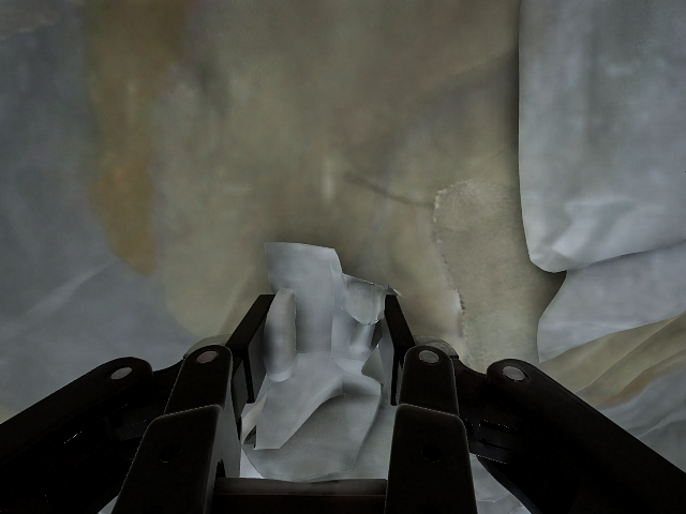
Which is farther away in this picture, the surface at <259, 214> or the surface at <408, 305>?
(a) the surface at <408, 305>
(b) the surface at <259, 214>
a
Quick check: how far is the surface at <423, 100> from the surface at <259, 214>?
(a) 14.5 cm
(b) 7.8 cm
b
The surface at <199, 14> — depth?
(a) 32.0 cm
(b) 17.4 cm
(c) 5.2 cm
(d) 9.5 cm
d
